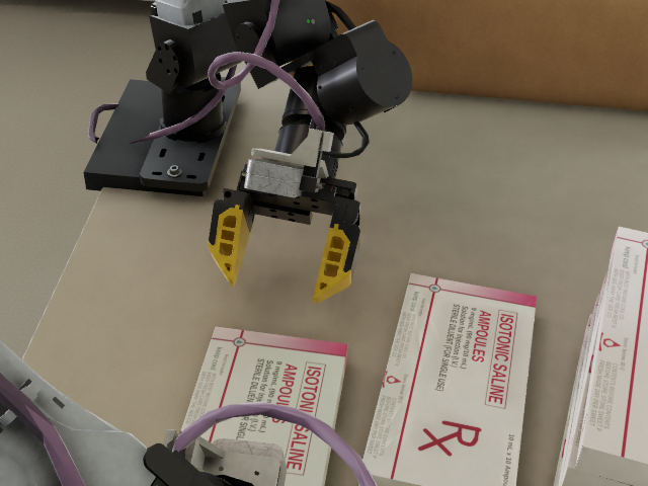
Estimate the camera's range to the spot at pixel (x=353, y=371). I need it in m. Tell me briefly.
Estimated at 0.823 meters.

Which one is deeper in the image, the spot at pixel (x=49, y=97) or the spot at pixel (x=261, y=371)? Answer in a sentence.
The spot at pixel (x=49, y=97) lies farther out.

What's the depth to the spot at pixel (x=480, y=197)? I need it in m. Tell me briefly.
About 1.008 meters from the camera.

depth from camera for the spot at pixel (x=513, y=96)
I need it in m. Tell me briefly.
Depth: 1.146 meters.

Is the spot at pixel (x=338, y=133) nearer to the camera than the spot at pixel (x=337, y=450), or the other way round? Answer in a sentence.
It's the spot at pixel (x=337, y=450).

